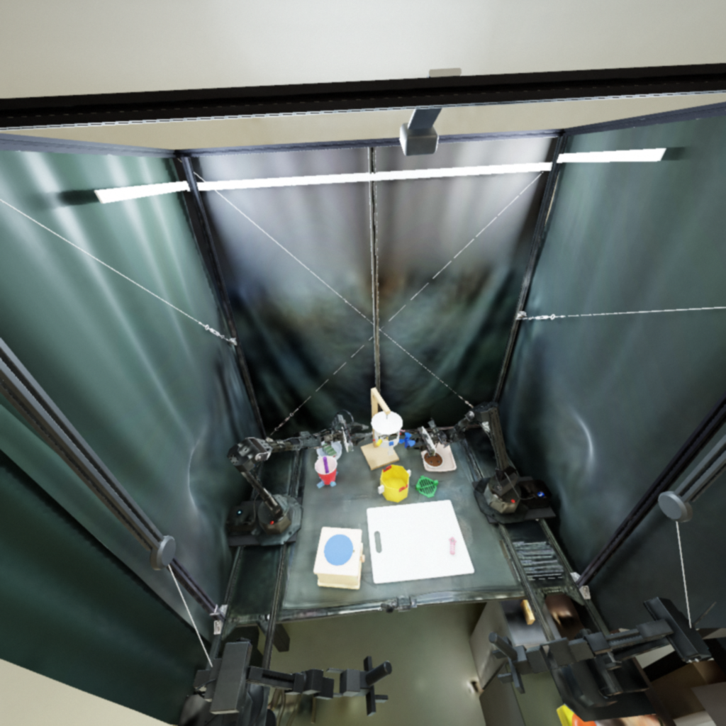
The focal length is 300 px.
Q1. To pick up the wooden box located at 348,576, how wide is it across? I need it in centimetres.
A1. Around 17cm.

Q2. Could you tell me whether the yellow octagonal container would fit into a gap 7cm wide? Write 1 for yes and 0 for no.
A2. 0

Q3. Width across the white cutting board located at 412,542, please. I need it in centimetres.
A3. Around 36cm.

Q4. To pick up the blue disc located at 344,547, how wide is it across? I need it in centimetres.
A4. Around 10cm.

